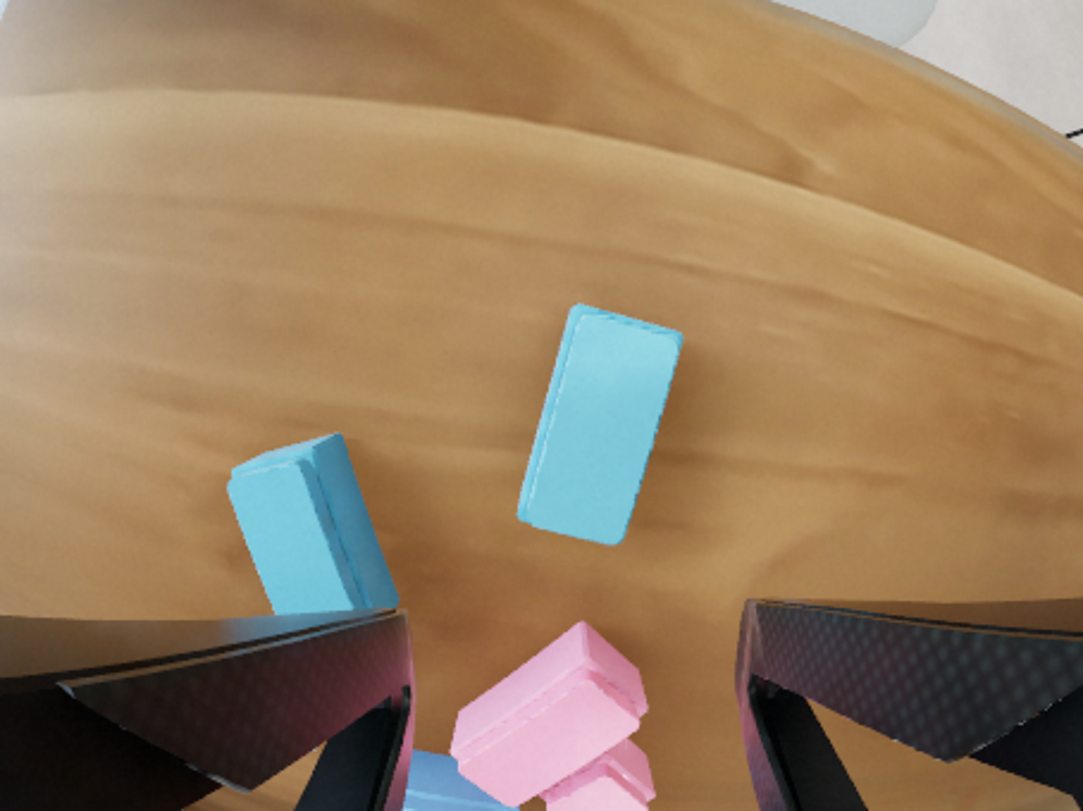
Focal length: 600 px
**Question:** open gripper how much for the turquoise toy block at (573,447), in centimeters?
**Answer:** 1.9

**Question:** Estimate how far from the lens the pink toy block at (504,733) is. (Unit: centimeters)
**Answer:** 10.4

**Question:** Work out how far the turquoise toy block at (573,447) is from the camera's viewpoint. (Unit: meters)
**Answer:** 0.098

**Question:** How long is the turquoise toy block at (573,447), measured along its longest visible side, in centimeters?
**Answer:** 3.9

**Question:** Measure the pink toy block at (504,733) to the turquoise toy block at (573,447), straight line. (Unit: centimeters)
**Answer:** 6.2

